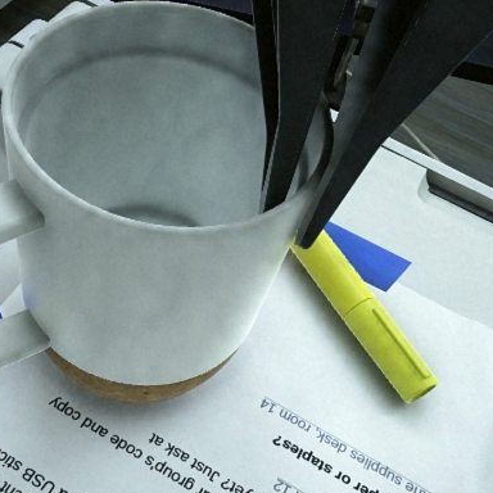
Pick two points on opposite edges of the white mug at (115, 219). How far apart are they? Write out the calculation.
Physical size ≈ 12.3 cm
Edges: (27, 356), (244, 21)
Size in the image = √((244 − 27)² + (356 − 21)²) = 399 px
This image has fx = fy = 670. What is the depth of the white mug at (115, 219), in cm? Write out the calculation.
Distance = focal length × physical size / size in the image = 670 × 12.3 / 399 = 20.7 cm
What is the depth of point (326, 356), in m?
0.279
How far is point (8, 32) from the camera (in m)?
1.859
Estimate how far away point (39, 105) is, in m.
0.192
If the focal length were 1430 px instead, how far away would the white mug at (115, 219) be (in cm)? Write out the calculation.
Distance = focal length × physical size / size in the image = 1430 × 12.3 / 399 = 44.1 cm
